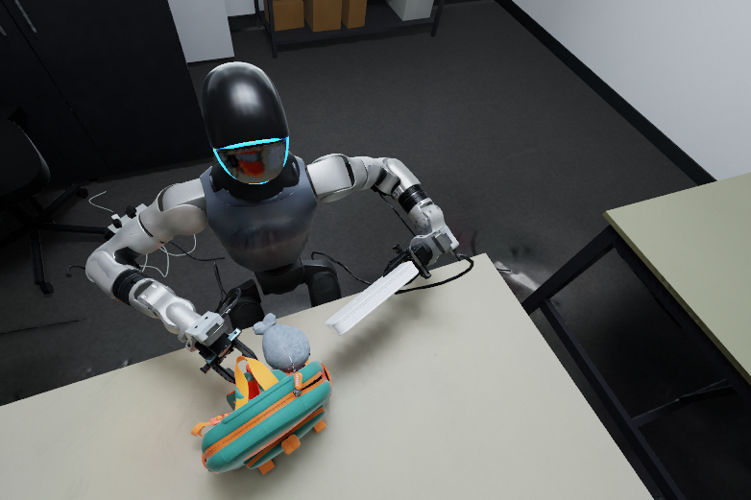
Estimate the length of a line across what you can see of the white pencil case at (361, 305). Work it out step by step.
True span ≈ 20.1 cm
Endpoints: (330, 331), (413, 264)
Span in pixels = √((413 − 330)² + (331 − 264)²) = 107 px
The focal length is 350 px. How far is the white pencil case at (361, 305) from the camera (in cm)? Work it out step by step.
Distance = focal length × true span ÷ span in pixels = 350 × 20.1 ÷ 107 = 65.7 cm
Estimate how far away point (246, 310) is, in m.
0.986
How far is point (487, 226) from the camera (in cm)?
205.0
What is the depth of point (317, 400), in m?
0.557
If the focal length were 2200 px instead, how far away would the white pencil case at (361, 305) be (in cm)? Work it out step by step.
Distance = focal length × true span ÷ span in pixels = 2200 × 20.1 ÷ 107 = 413.3 cm
